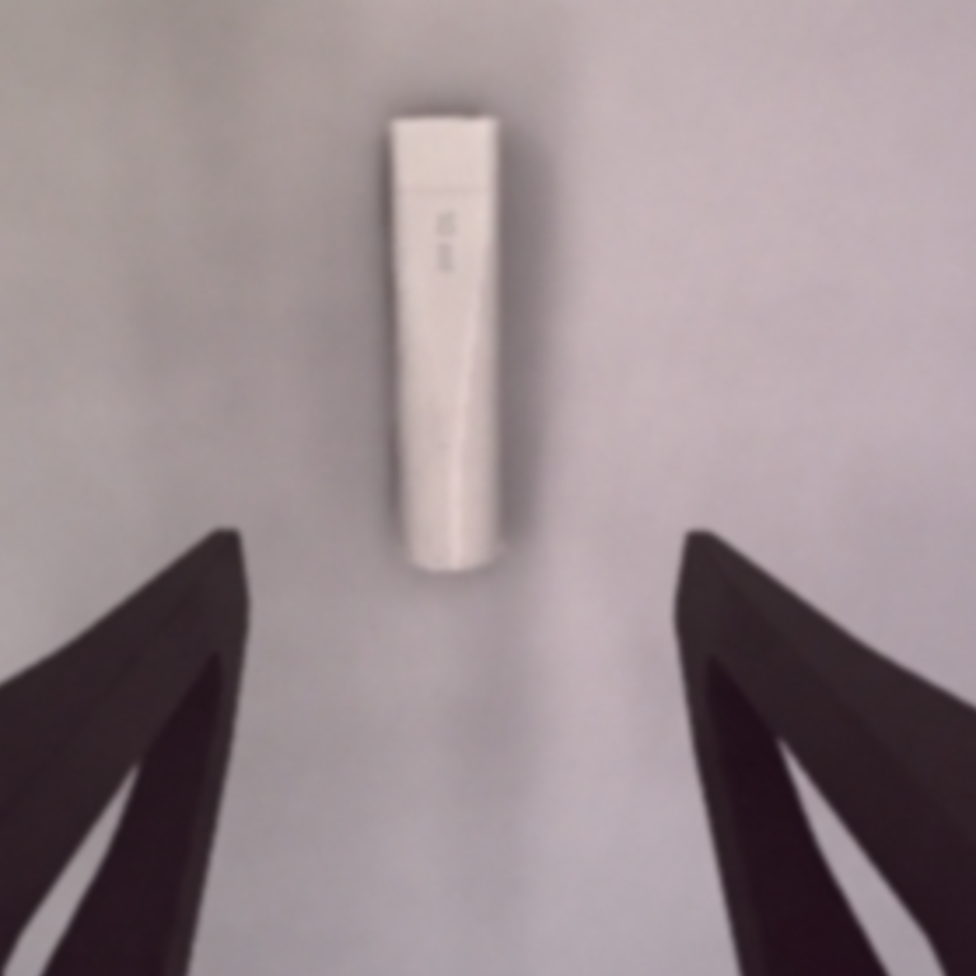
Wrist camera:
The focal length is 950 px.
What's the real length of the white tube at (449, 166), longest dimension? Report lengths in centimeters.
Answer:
6.1 cm
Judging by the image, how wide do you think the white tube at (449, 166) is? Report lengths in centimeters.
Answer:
1.9 cm
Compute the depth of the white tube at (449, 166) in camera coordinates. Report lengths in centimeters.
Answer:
17.0 cm
